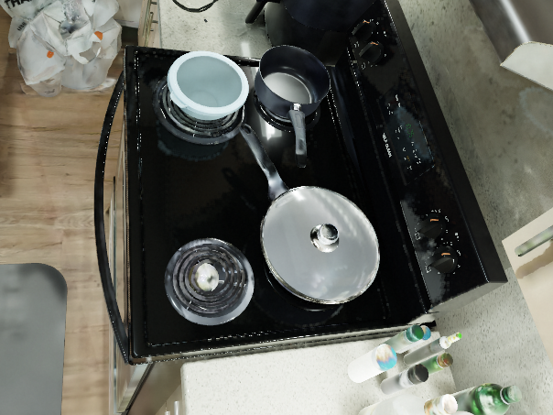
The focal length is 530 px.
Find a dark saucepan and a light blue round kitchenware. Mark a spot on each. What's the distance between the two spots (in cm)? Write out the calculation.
Dark saucepan: at (283, 81), depth ≈ 143.9 cm
Light blue round kitchenware: at (221, 75), depth ≈ 125.1 cm
Offset in the image plane ≈ 13.8 cm
Depth offset = 143.9 - 125.1 = 18.8 cm
Distance = √(offset in the image plane² + depth offset²) = √(13.8² + 18.8²) = 23.3 cm
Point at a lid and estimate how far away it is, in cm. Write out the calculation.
Pixel: (334, 235)
Opposite edges: (274, 199), (365, 290)
Apparent size = √((365 - 274)² + (290 - 199)²) = 129 px
Physical size ≈ 27.1 cm
Distance = focal length × physical size / apparent size = 530 × 27.1 / 129 = 111.3 cm
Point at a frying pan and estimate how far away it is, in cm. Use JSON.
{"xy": [273, 182], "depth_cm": 118.0}
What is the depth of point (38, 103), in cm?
217.2
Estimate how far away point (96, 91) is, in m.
2.306
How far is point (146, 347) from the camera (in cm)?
95.5
